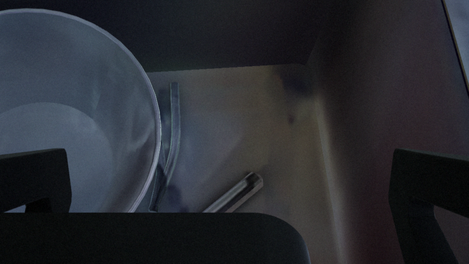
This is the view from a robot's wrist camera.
Pixel 377,150 left of the gripper? Return a boolean. False
For alignment with the metal whisk, how much vertical motion in the tool frame does the gripper need, in mm? Just 225 mm down.
how far forward along the tool axis is the metal whisk relative to the finger tips
[mm] Around 383 mm forward.
